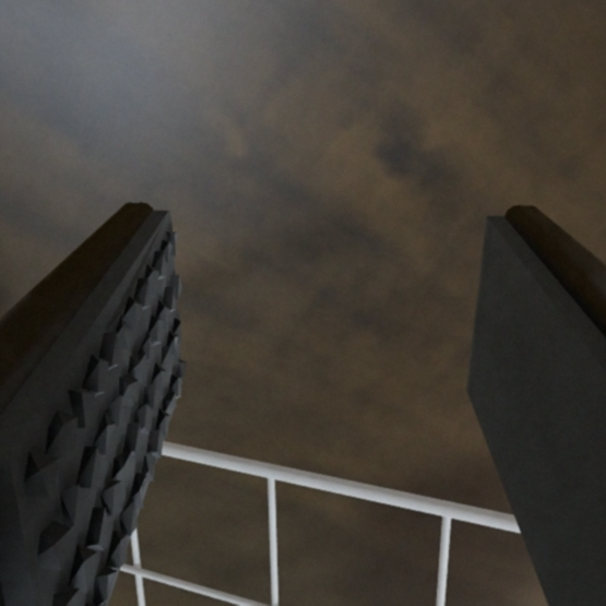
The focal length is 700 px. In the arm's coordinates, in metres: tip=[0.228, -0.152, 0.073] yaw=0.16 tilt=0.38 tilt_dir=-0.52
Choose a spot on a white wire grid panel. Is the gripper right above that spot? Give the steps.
White wire grid panel: pixel (303, 477)
Spot straight below the gripper: (169, 6)
Error right in the picture ~ 0.012 m
Error up in the picture ~ -0.102 m
Picture right, in the arm's axes = (cos(yaw), sin(yaw)) = (cos(0.16), sin(0.16)) = (0.987, 0.159)
Picture up, in the arm's axes = (-sin(yaw), cos(yaw)) = (-0.159, 0.987)
Move = error right * picture right + error up * picture up = 0.012 * (0.987, 0.159) + (-0.102) * (-0.159, 0.987) = (0.028, -0.099) m
Goal = tip + move = (0.228, -0.152) + (0.028, -0.099) = (0.256, -0.251) m
Length of the move = sqrt(0.028**2 + (-0.099)**2) = 0.103 m
Lined up (within 0.02 m)? 0.103 >= 0.02, so no
